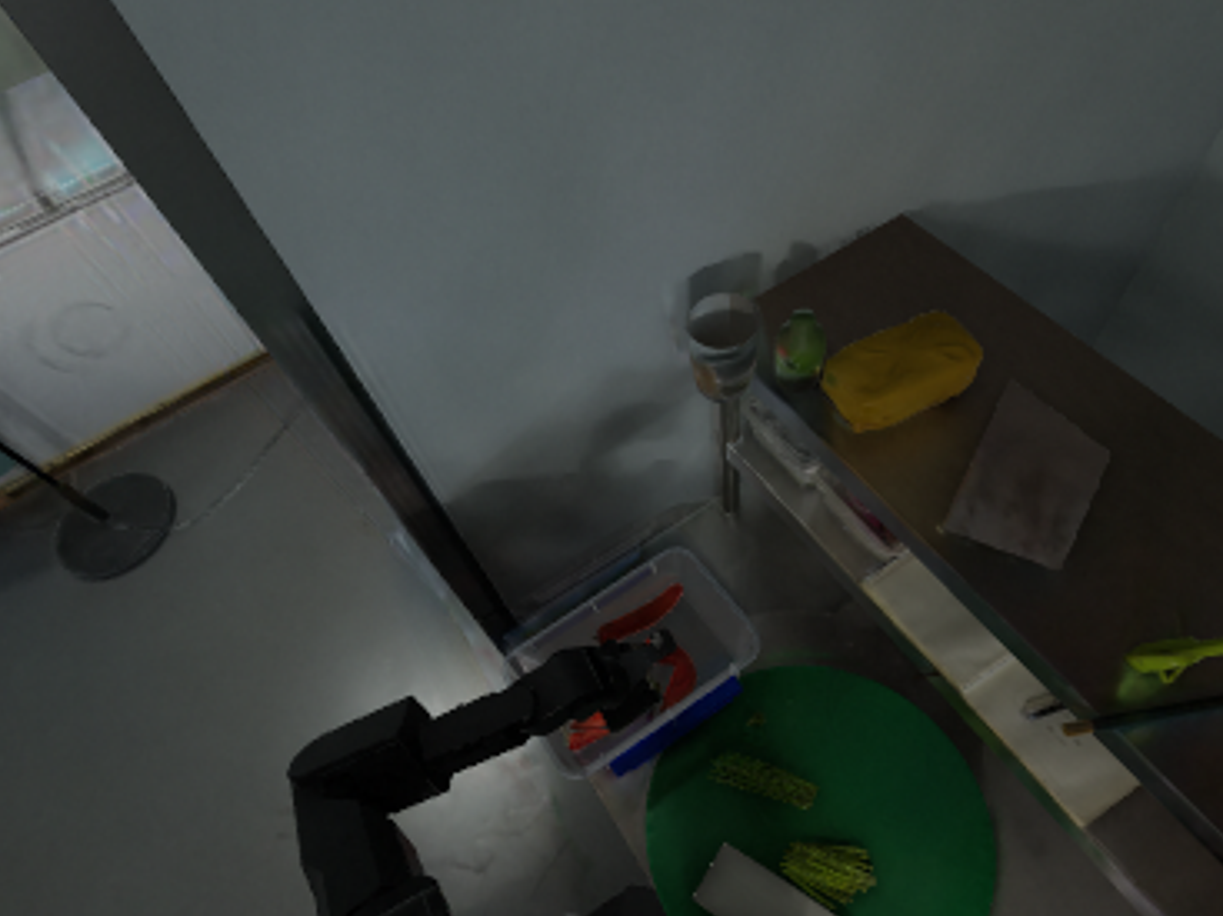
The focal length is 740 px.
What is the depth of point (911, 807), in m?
1.022
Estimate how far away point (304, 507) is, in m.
2.506
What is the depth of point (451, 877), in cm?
187.4
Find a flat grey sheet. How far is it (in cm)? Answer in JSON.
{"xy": [1031, 481], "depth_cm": 81.1}
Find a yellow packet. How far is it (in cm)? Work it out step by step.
Location: (918, 371)
Edge pixels: (830, 403), (972, 338)
Apparent span = √((972 − 830)² + (403 − 338)²) = 156 px
True span ≈ 17.1 cm
Distance from the camera = focal length × true span ÷ apparent span = 740 × 17.1 ÷ 156 = 81.1 cm
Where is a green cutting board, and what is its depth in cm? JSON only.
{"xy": [944, 831], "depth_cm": 100.3}
